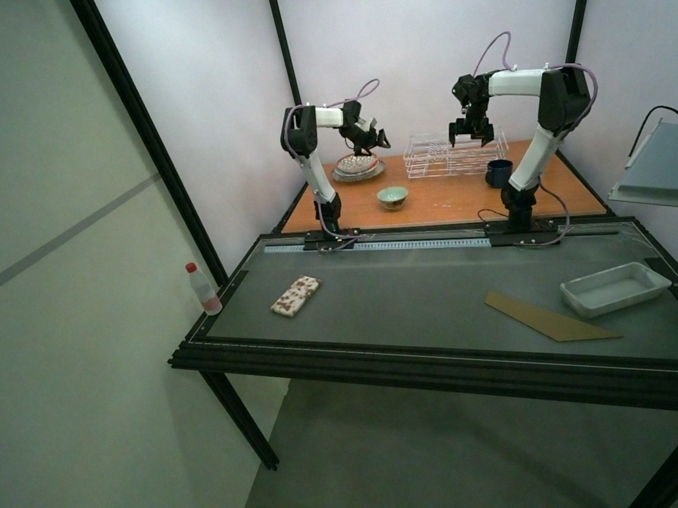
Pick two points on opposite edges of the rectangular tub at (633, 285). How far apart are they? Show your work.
True size ≈ 9.7 cm
Opposite edges: (610, 268), (622, 307)
Apparent size = √((622 − 610)² + (307 − 268)²) = 41 px
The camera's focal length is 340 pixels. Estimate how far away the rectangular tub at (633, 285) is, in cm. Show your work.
Depth = focal length × true size ÷ apparent size = 340 × 9.7 ÷ 41 = 80.4 cm
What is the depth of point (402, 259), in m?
1.042
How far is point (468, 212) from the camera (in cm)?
118.6
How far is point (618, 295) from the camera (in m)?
0.775
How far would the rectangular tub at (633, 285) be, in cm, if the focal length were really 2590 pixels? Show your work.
Depth = focal length × true size ÷ apparent size = 2590 × 9.7 ÷ 41 = 612.8 cm
